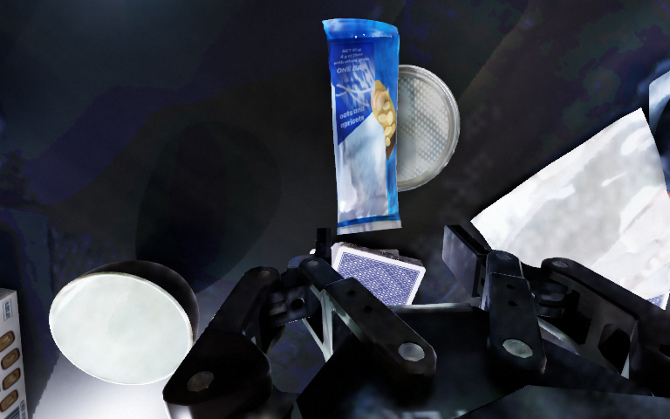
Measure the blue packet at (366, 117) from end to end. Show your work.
Actual size ≈ 13.5 cm
Opposite edges: (360, 19), (374, 230)
Size in the image = √((374 − 360)² + (230 − 19)²) = 211 px
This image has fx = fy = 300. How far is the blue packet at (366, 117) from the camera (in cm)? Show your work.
Depth = focal length × actual size / size in the image = 300 × 13.5 / 211 = 19.2 cm
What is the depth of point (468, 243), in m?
0.142
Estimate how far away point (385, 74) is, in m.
0.191
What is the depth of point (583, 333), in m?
0.112
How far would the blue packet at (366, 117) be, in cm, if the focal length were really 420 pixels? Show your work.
Depth = focal length × actual size / size in the image = 420 × 13.5 / 211 = 26.9 cm
